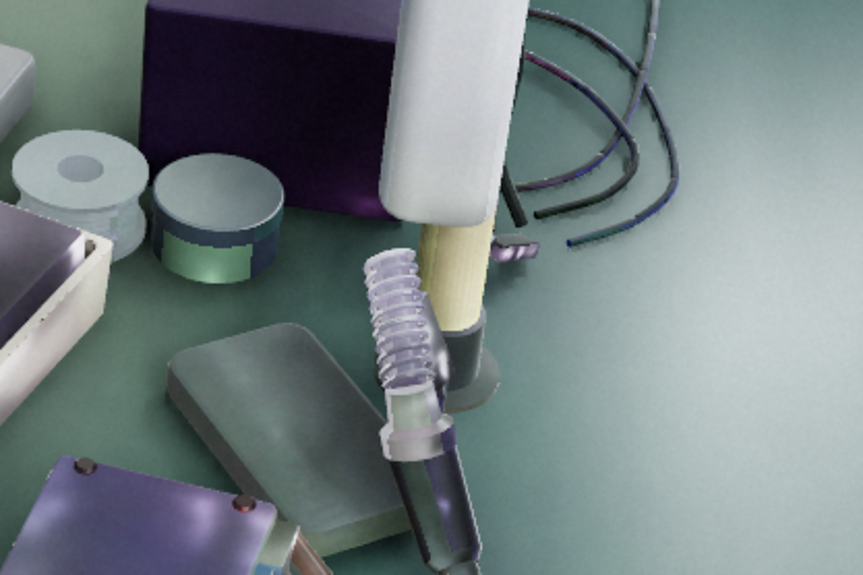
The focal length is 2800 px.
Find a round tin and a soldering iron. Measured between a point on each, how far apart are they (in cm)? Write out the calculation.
Round tin: at (226, 234), depth ≈ 116.5 cm
Soldering iron: at (441, 499), depth ≈ 102.0 cm
Difference in the image plane ≈ 13.4 cm
Depth difference = 116.5 - 102.0 = 14.5 cm
Straight-line distance = √(difference in the image plane² + depth difference²) = √(13.4² + 14.5²) = 19.7 cm
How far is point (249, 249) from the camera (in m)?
1.18
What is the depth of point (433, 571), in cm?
102.7
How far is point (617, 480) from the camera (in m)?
1.10
